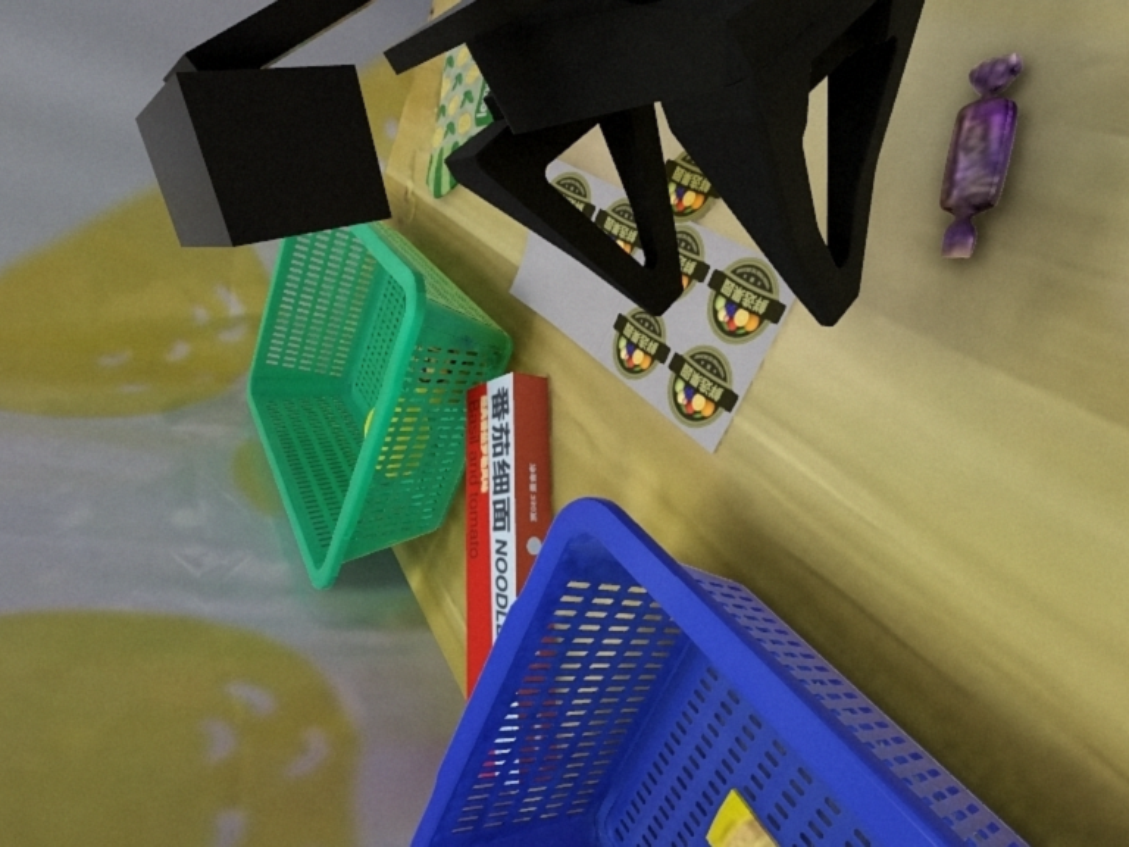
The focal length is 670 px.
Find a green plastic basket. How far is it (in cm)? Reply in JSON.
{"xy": [381, 365], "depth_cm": 73.2}
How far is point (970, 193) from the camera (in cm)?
27.3
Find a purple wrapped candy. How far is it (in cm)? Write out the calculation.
Position in the image: (969, 186)
Edges: (956, 257), (1001, 55)
Apparent size = sqrt((1001 - 956)^2 + (257 - 55)^2) = 207 px
True size ≈ 8.1 cm
Depth = focal length * true size / apparent size = 670 * 8.1 / 207 = 26.2 cm
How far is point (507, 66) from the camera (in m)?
0.143
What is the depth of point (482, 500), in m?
0.492
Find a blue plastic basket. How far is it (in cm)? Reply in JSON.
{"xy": [696, 737], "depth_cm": 36.0}
